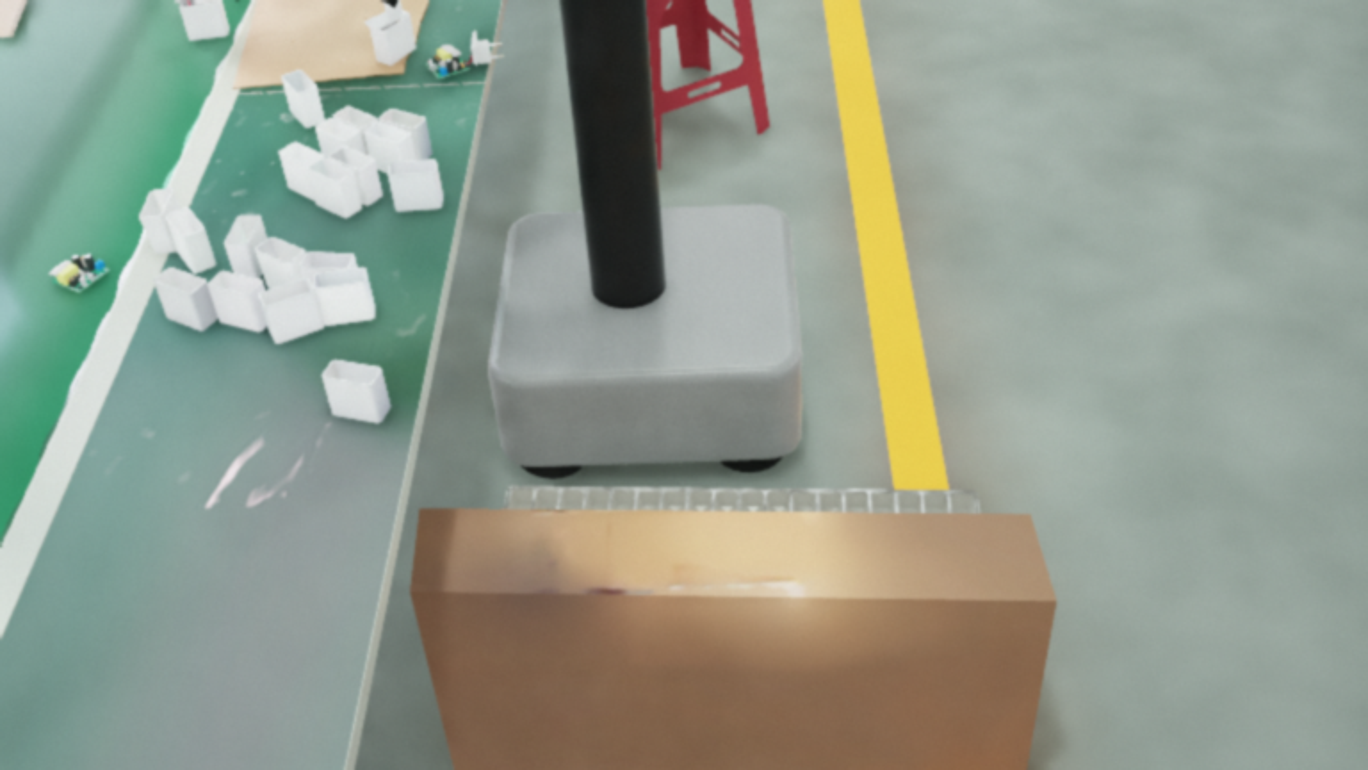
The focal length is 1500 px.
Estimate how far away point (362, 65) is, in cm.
216.8
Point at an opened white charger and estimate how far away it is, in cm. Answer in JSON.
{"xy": [451, 61], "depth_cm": 212.9}
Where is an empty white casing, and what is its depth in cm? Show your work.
Pixel: (182, 289)
Edges: (176, 269), (196, 329)
Apparent span = √((196 - 176)² + (329 - 269)²) = 63 px
Real span ≈ 7.4 cm
Depth = focal length · real span / apparent span = 1500 · 7.4 / 63 = 176.2 cm
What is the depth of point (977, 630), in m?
1.901
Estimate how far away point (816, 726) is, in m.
2.054
